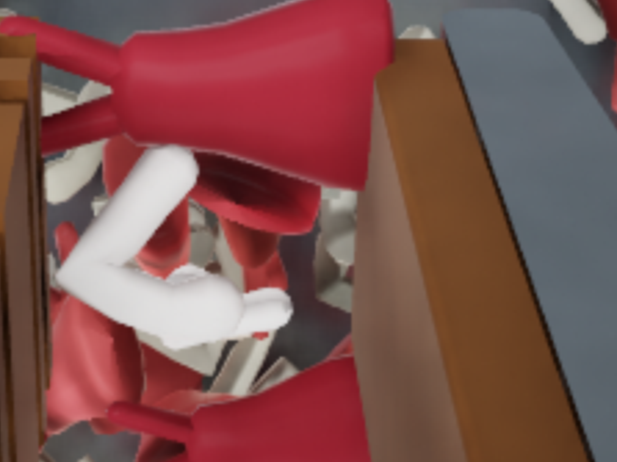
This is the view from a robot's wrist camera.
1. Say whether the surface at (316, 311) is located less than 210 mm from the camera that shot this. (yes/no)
Yes.
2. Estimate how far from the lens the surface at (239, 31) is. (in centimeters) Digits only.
6.7
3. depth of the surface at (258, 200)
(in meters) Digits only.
0.097
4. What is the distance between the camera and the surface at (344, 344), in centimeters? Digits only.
11.4
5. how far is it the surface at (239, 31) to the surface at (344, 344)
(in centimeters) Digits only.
4.9
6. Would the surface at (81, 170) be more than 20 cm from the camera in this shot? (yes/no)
No.
